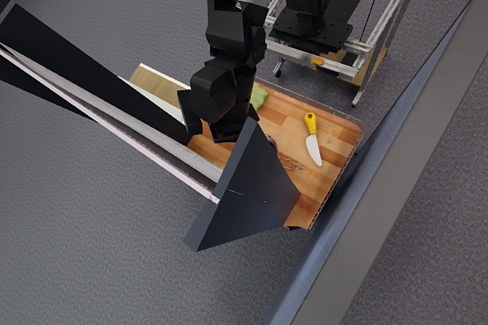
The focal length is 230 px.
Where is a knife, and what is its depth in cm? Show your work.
Position in the image: (310, 118)
Opposite edges: (308, 112), (315, 161)
Size in pixels = √((315 - 308)² + (161 - 112)²) = 49 px
Real size ≈ 12.0 cm
Distance = focal length × real size / size in pixels = 230 × 12.0 / 49 = 56.3 cm
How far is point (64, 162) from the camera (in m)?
1.570
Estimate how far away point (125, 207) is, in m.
1.351
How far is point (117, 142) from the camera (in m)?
1.483
